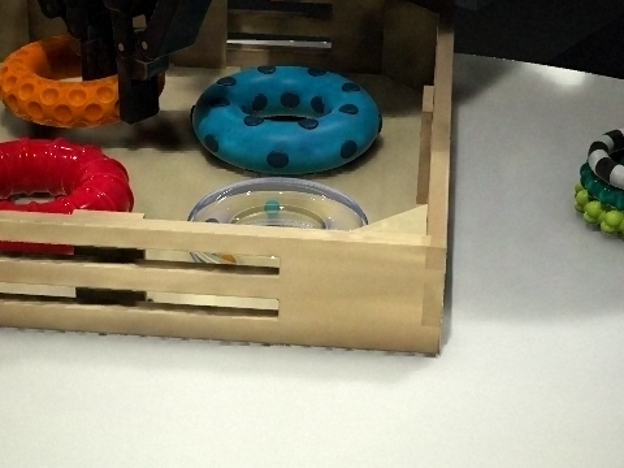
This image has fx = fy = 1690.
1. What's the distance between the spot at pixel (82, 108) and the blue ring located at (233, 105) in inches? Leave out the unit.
3.0
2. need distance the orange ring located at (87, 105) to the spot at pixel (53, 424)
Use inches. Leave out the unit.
9.2
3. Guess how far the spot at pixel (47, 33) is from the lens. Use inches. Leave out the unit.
38.4
